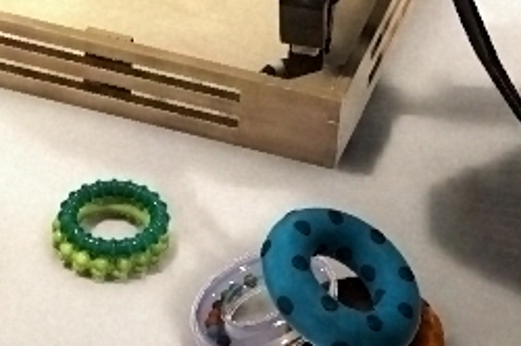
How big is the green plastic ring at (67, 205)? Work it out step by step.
Actual span ≈ 6.5 cm
Edge pixels: (56, 218), (170, 218)
Span in the image = 170 - 56 = 114 px
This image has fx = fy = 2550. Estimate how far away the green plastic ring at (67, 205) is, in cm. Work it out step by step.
Depth = focal length × actual span / span in the image = 2550 × 6.5 / 114 = 145.4 cm
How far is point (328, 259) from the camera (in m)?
1.478
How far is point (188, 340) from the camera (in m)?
1.411
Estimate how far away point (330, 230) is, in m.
1.400
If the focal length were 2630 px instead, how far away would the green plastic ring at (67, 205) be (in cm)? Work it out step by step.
Depth = focal length × actual span / span in the image = 2630 × 6.5 / 114 = 150.0 cm
